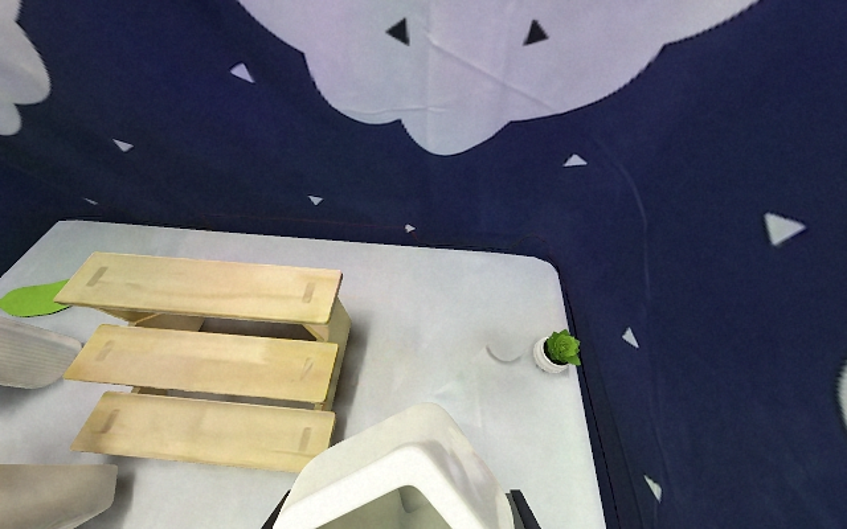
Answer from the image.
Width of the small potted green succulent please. The small potted green succulent: about 7.0 cm.
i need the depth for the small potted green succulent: Roughly 39.1 cm.
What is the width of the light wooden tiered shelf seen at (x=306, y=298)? Just about 31.2 cm.
